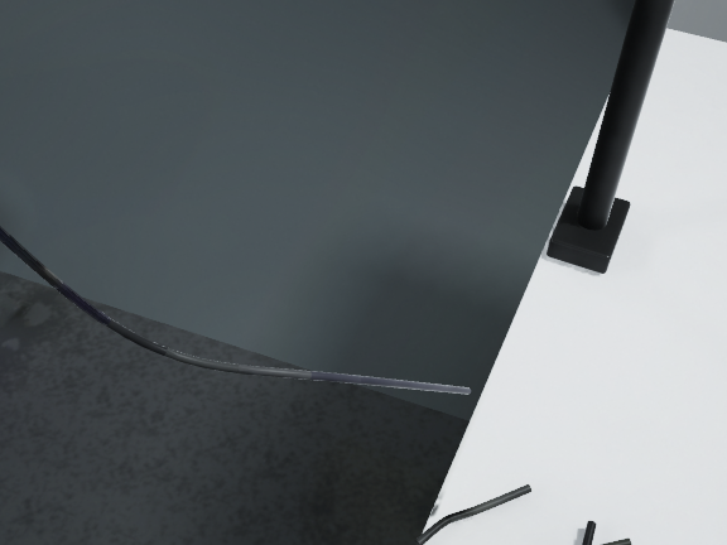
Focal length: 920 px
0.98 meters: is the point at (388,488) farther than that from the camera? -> yes
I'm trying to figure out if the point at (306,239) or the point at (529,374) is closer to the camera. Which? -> the point at (529,374)
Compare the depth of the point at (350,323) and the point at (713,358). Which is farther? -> the point at (350,323)
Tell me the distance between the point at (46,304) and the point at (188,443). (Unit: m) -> 0.46 meters
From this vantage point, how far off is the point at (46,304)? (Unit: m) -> 1.86 meters
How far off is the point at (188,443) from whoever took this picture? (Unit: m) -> 1.64 meters
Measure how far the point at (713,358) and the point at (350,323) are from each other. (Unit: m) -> 1.06 meters
